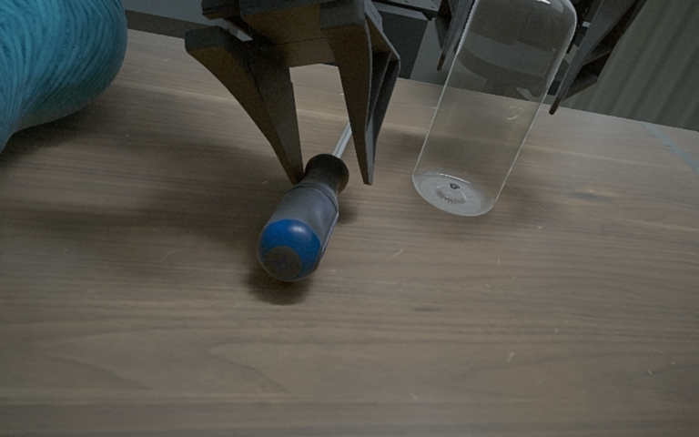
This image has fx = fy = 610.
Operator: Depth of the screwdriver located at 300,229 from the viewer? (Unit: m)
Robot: 0.297 m.
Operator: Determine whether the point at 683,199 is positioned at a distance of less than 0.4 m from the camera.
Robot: No.
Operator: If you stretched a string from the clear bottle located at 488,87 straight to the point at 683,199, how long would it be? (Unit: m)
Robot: 0.282 m.
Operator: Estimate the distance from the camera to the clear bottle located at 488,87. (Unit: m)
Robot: 0.364 m.
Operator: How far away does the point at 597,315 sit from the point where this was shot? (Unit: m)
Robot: 0.364 m.
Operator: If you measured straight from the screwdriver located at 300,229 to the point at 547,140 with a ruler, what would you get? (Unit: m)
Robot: 0.353 m.
